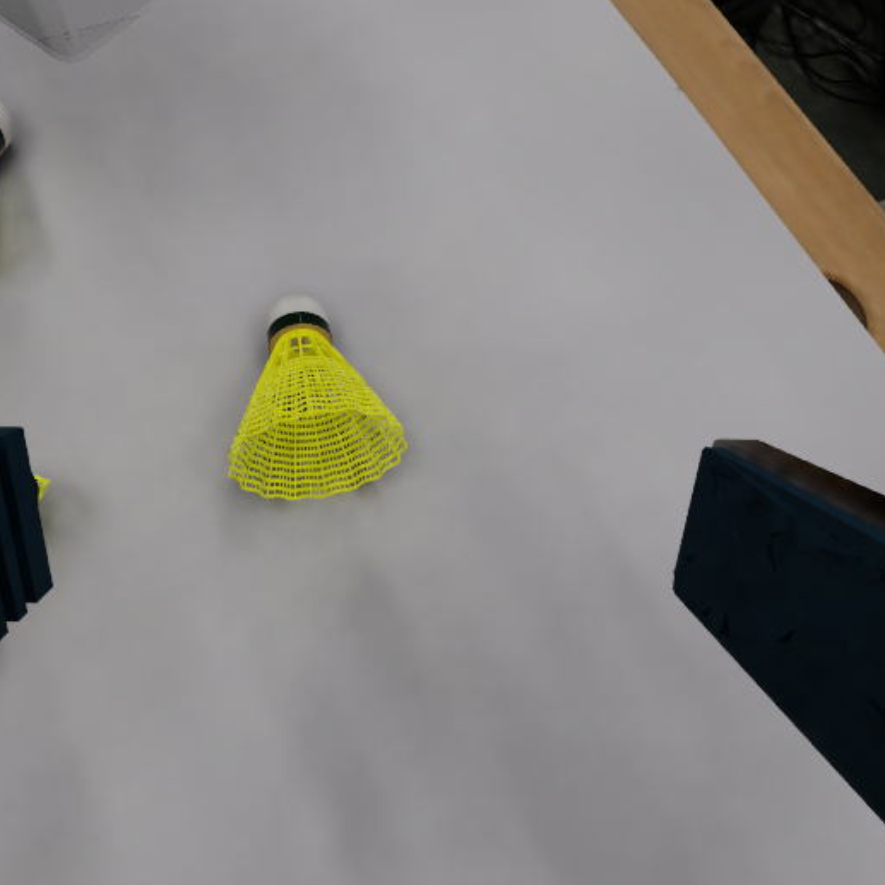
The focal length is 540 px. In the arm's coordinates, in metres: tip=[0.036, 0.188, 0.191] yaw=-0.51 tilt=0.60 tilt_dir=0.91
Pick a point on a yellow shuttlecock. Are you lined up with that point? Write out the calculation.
Yellow shuttlecock: pixel (285, 322)
Spot straight below the gripper: (324, 565)
Gap right in the image ≈ -0.020 m
Gap up in the image ≈ 0.092 m
Image right, in the arm's axes = (cos(yaw), sin(yaw)) = (cos(-0.51), sin(-0.51)) = (0.873, -0.488)
Image up, in the arm's axes = (-sin(yaw), cos(yaw)) = (0.488, 0.873)
Move = gap right × image right + gap up × image up = -0.020 × (0.873, -0.488) + 0.092 × (0.488, 0.873) = (0.027, 0.090) m
Target = tip + move = (0.036, 0.188) + (0.027, 0.090) = (0.063, 0.278) m
Distance to move = √(0.027² + 0.090²) = 0.094 m
Lined up (within 0.02 m)? 0.094 ≥ 0.02, so no
